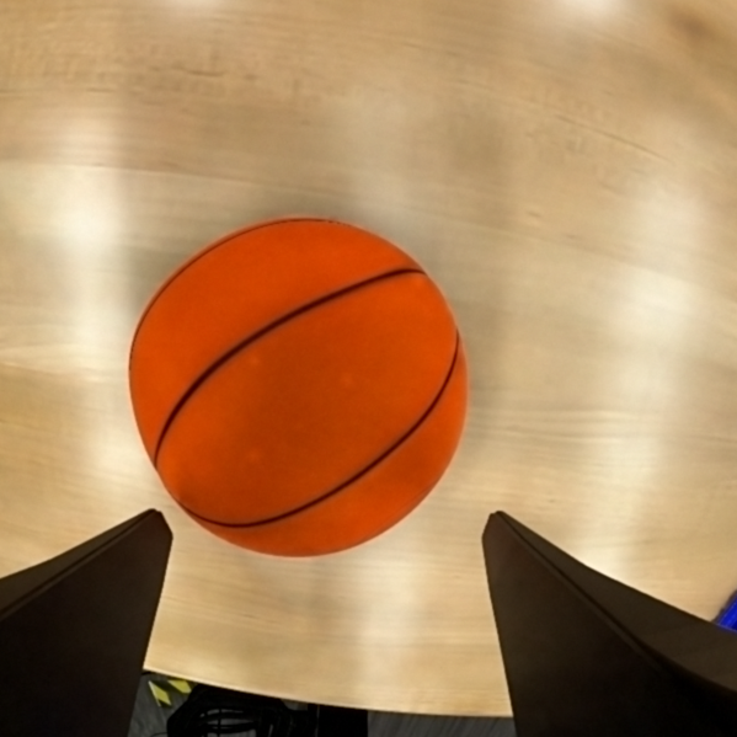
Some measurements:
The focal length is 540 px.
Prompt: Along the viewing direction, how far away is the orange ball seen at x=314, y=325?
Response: Approx. 102 millimeters

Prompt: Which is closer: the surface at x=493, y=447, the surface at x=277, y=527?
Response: The surface at x=277, y=527

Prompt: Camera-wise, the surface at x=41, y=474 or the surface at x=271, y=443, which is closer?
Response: The surface at x=271, y=443

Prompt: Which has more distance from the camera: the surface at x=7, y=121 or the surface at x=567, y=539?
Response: The surface at x=567, y=539

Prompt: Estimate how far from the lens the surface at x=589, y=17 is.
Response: Approx. 149 millimeters

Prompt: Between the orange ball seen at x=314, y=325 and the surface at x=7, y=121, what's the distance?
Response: Approx. 156 millimeters

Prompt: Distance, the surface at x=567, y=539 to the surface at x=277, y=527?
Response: Approx. 148 millimeters

